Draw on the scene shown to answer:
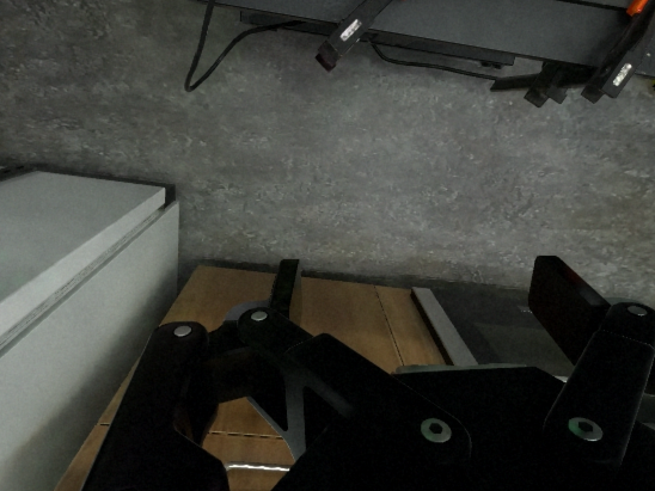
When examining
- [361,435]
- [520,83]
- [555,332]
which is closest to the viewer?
[361,435]

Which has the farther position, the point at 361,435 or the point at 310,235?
the point at 310,235

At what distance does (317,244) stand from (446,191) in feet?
1.247

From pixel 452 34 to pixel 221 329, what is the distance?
0.370 meters

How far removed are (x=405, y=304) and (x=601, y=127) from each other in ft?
2.310

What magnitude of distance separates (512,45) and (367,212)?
2.676 feet

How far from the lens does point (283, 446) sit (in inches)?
22.64

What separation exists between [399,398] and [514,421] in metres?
0.024

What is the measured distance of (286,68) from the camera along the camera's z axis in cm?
108.4

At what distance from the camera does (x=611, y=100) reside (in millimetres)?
1144

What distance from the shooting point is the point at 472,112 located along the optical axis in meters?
1.137

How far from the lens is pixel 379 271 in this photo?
4.144 feet

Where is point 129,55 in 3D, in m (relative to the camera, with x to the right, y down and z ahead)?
(-0.469, -0.451, 1.059)

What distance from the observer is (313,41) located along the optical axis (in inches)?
42.03

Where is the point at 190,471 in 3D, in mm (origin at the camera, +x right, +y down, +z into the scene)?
(-23, 38, 74)

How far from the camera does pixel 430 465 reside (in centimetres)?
6.8

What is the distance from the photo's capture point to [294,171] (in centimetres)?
116.2

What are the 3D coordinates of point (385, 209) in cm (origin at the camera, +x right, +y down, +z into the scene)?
(15.9, -9.7, 120.6)

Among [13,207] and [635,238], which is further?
[635,238]

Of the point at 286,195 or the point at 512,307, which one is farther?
the point at 286,195

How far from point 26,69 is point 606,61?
119.7 centimetres

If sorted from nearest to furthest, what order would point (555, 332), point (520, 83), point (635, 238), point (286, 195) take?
1. point (555, 332)
2. point (520, 83)
3. point (286, 195)
4. point (635, 238)

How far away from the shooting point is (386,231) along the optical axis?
1226mm
